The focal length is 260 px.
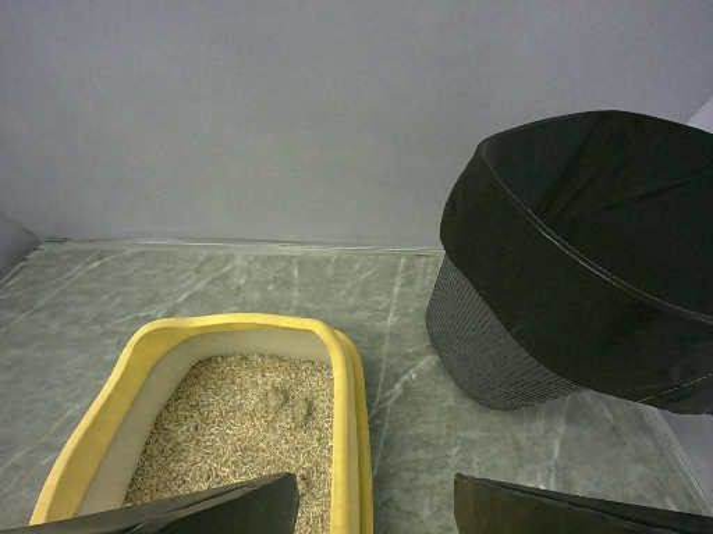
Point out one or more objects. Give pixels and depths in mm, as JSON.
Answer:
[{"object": "trash bin", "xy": [493, 378], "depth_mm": 304}]

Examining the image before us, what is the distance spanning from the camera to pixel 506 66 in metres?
0.342

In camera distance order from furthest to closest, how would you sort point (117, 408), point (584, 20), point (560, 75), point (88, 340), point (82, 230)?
point (82, 230)
point (88, 340)
point (560, 75)
point (584, 20)
point (117, 408)

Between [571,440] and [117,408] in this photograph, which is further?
[571,440]

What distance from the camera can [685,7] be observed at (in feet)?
0.989

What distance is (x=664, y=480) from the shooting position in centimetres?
32.8

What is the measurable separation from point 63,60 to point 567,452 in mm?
838

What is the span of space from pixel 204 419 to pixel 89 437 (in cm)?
11.5

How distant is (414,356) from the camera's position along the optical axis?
1.386 feet

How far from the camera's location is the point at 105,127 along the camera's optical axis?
398mm

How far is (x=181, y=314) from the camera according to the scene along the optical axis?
46.1 centimetres

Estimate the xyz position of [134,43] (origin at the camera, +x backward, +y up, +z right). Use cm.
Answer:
(-32.2, 27.9, -27.7)

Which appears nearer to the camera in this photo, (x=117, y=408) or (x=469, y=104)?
(x=117, y=408)

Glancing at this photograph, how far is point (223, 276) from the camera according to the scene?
51.8cm

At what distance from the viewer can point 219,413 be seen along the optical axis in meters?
0.338

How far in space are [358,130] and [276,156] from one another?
0.473ft

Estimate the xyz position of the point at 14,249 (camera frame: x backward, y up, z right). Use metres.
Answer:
(-0.550, 0.037, -0.728)

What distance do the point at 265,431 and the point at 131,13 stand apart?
0.531m
